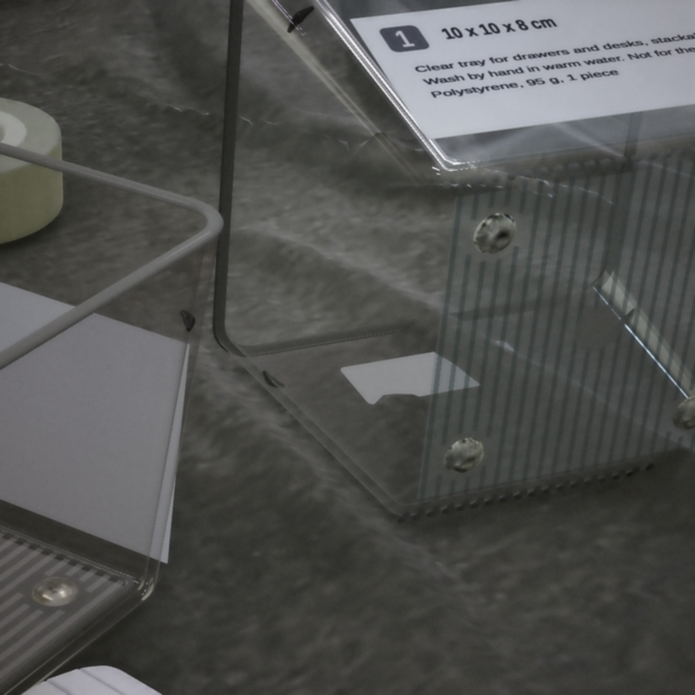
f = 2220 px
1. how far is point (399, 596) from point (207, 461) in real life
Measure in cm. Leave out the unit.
6
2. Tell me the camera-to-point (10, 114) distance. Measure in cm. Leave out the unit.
56
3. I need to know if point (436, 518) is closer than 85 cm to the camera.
yes
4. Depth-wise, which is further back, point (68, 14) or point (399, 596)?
point (68, 14)
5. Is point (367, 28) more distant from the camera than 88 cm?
no
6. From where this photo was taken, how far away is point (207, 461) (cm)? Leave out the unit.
45
